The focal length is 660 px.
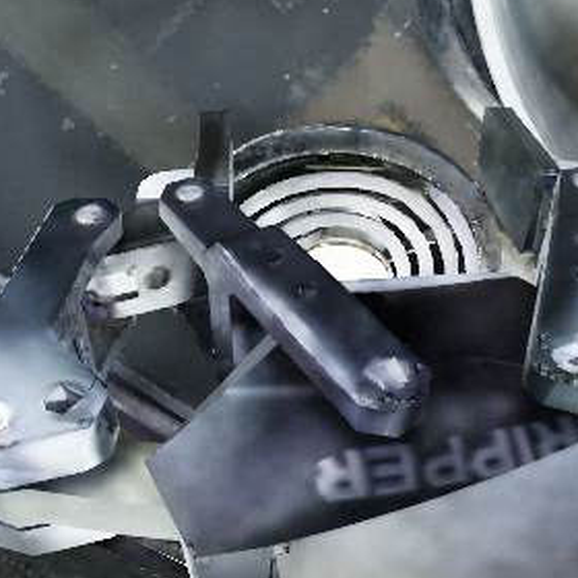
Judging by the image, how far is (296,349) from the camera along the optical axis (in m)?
0.087

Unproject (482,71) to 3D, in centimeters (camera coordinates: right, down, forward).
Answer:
(9.2, -9.9, 29.0)

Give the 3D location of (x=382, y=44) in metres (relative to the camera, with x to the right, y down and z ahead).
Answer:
(0.043, -0.108, 0.279)

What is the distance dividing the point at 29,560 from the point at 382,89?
284 millimetres

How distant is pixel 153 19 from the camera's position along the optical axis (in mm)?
272

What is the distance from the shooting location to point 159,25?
10.79 inches

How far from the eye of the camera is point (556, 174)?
0.132 m

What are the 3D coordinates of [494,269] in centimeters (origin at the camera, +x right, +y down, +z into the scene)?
(11.1, -0.8, 35.0)

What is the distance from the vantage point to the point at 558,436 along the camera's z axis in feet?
0.259

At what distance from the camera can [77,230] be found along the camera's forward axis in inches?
4.34

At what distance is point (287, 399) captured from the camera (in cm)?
8.8

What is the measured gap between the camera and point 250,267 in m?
0.096

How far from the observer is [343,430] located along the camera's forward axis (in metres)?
0.082
